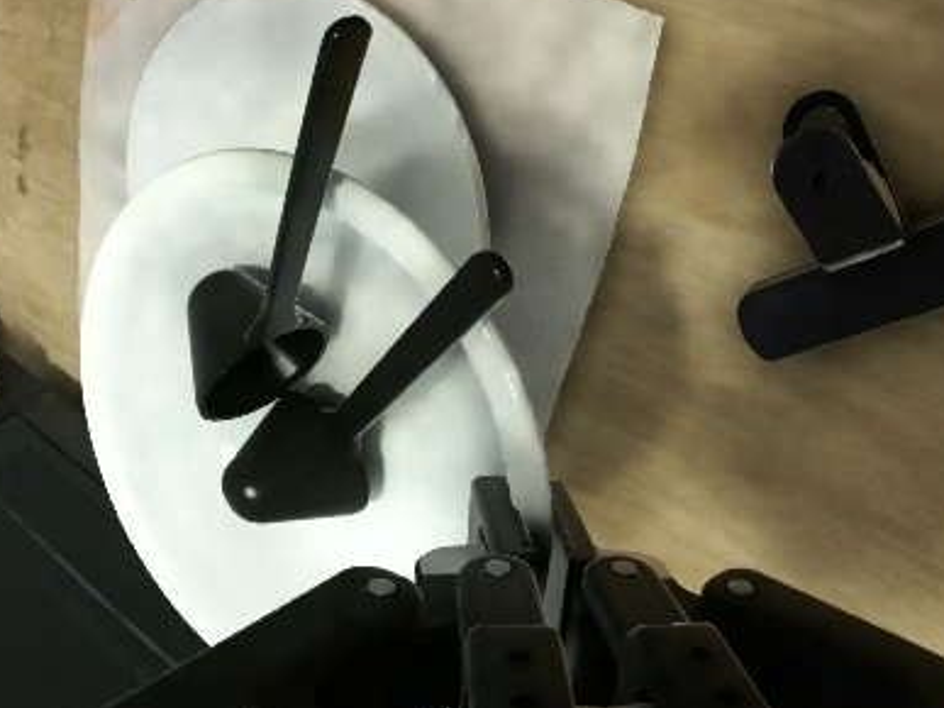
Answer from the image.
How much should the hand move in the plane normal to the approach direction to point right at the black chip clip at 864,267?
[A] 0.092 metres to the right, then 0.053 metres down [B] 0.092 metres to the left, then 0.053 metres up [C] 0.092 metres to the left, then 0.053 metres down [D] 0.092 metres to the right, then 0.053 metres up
[D] 0.092 metres to the right, then 0.053 metres up
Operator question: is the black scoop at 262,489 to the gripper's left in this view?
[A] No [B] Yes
[B] Yes
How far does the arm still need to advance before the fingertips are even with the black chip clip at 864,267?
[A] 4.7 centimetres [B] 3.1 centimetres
[B] 3.1 centimetres
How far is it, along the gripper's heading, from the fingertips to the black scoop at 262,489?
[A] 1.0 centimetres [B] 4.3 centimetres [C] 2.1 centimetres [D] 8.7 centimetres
[C] 2.1 centimetres
